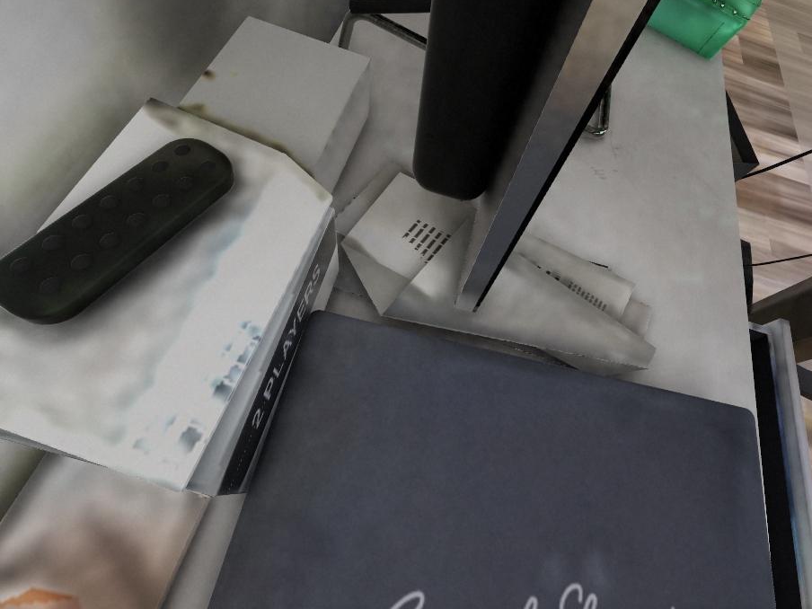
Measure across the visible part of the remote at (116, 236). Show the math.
Physical size ≈ 4.0 cm
Opposite edges: (89, 196), (137, 266)
Size in the image = √((137 - 89)² + (266 - 196)²) = 85 px
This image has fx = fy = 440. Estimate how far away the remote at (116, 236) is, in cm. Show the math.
Depth = focal length · physical size / size in the image = 440 · 4.0 / 85 = 20.7 cm
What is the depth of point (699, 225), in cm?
43.3
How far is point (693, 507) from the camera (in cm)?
26.8
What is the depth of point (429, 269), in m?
0.312
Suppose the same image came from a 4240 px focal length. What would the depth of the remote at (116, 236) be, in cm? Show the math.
Depth = focal length · physical size / size in the image = 4240 · 4.0 / 85 = 199.5 cm
